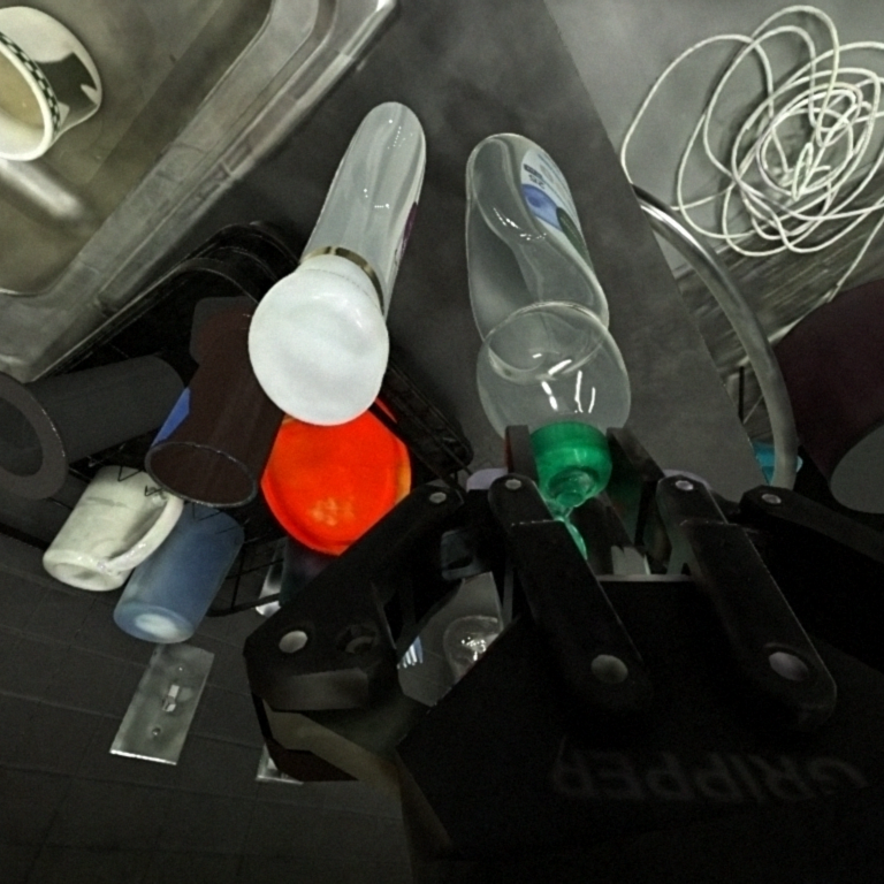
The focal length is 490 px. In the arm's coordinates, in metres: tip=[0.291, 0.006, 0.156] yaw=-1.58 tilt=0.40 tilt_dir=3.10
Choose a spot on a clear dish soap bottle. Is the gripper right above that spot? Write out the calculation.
Clear dish soap bottle: at (577, 367)
Going straight down, the gripper lands at: (526, 197)
Gap right in the image ≈ 0.003 m
Gap up in the image ≈ 0.023 m (measured in the arm's xy plane; from this camera angle, the point appears below the landing spot)
Image right, in the arm's axes = (cos(yaw), sin(yaw)) = (cos(-1.58), sin(-1.58)) = (-0.009, -1.000)
Image up, in the arm's axes = (-sin(yaw), cos(yaw)) = (1.000, -0.009)
Move = gap right · image right + gap up · image up = 0.003 · (-0.009, -1.000) + 0.023 · (1.000, -0.009) = (0.023, -0.003) m
Goal = tip + move = (0.291, 0.006) + (0.023, -0.003) = (0.314, 0.003) m
Distance to move = √(0.023² + (-0.003)²) = 0.023 m
Lined up (within 0.02 m)? 0.023 ≥ 0.02, so no
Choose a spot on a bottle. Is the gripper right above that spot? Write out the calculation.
Bottle: at (326, 359)
Going straight down, the gripper lands at: (526, 197)
Gap right in the image ≈ -0.084 m
Gap up in the image ≈ 0.016 m (measured in the arm's xy plane; from this camera angle, the point appears below the landing spot)
Image right, in the arm's axes = (cos(yaw), sin(yaw)) = (cos(-1.58), sin(-1.58)) = (-0.009, -1.000)
Image up, in the arm's axes = (-sin(yaw), cos(yaw)) = (1.000, -0.009)
Move = gap right · image right + gap up · image up = -0.084 · (-0.009, -1.000) + 0.016 · (1.000, -0.009) = (0.017, 0.084) m
Goal = tip + move = (0.291, 0.006) + (0.017, 0.084) = (0.308, 0.090) m
Distance to move = √(0.017² + 0.084²) = 0.086 m
Lined up (within 0.02 m)? 0.086 ≥ 0.02, so no
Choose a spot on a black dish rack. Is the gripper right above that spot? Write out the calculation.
Black dish rack: at (168, 282)
Going straight down, the gripper lands at: (526, 197)
Gap right in the image ≈ -0.191 m
Gap up in the image ≈ -0.006 m
Image right, in the arm's axes = (cos(yaw), sin(yaw)) = (cos(-1.58), sin(-1.58)) = (-0.009, -1.000)
Image up, in the arm's axes = (-sin(yaw), cos(yaw)) = (1.000, -0.009)
Move = gap right · image right + gap up · image up = -0.191 · (-0.009, -1.000) + (-0.006) · (1.000, -0.009) = (-0.004, 0.191) m
Goal = tip + move = (0.291, 0.006) + (-0.004, 0.191) = (0.287, 0.197) m
Distance to move = √((-0.004)² + 0.191²) = 0.191 m
Lined up (within 0.02 m)? 0.191 ≥ 0.02, so no
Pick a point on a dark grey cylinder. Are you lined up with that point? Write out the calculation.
Dark grey cylinder: at (139, 398)
Going straight down, the gripper lands at: (526, 197)
Gap right in the image ≈ -0.264 m
Gap up in the image ≈ -0.104 m
Image right, in the arm's axes = (cos(yaw), sin(yaw)) = (cos(-1.58), sin(-1.58)) = (-0.009, -1.000)
Image up, in the arm's axes = (-sin(yaw), cos(yaw)) = (1.000, -0.009)
Move = gap right · image right + gap up · image up = -0.264 · (-0.009, -1.000) + (-0.104) · (1.000, -0.009) = (-0.102, 0.265) m
Goal = tip + move = (0.291, 0.006) + (-0.102, 0.265) = (0.189, 0.271) m
Distance to move = √((-0.102)² + 0.265²) = 0.284 m
Lined up (within 0.02 m)? 0.284 ≥ 0.02, so no
